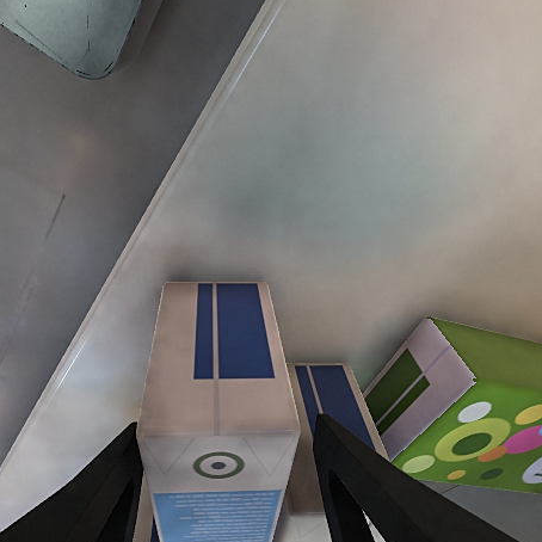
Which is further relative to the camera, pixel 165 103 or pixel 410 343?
pixel 165 103

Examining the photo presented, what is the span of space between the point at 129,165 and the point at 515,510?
0.885 meters

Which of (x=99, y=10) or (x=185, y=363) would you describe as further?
(x=99, y=10)

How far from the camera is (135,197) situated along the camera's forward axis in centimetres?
88.5

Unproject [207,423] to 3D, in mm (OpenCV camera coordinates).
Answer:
(-15, 36, 79)

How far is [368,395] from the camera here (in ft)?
0.570

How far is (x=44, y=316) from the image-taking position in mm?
1037

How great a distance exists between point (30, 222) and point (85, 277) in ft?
0.673

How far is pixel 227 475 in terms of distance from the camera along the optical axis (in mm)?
88

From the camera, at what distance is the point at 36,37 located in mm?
493

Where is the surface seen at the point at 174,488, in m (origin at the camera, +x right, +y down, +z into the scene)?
(-0.026, 0.059, 0.089)

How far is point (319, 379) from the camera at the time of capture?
0.153 metres

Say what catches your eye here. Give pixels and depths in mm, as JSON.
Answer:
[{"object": "carton", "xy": [207, 398], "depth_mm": 85}]

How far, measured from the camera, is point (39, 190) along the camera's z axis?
83.5 cm

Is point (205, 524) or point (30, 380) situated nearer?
point (205, 524)

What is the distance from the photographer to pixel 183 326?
10.6cm

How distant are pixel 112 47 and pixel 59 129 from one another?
1.178 feet
